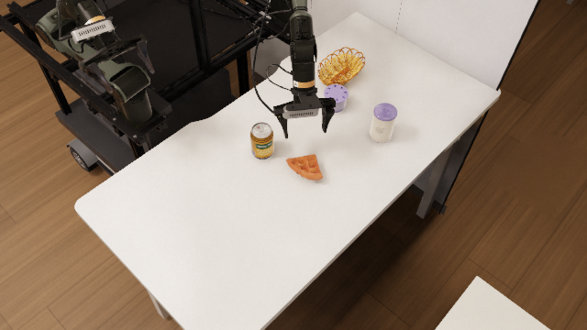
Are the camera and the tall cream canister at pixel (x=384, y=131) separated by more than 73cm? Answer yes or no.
yes
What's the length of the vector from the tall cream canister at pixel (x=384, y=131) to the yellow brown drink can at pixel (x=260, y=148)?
approx. 36cm
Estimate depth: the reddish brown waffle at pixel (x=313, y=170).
approx. 141cm
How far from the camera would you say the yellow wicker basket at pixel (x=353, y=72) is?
approx. 169cm
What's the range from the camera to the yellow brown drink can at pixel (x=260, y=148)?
approx. 142cm
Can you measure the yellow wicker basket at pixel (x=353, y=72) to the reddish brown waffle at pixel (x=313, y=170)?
approx. 45cm
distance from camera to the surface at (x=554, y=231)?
approx. 221cm
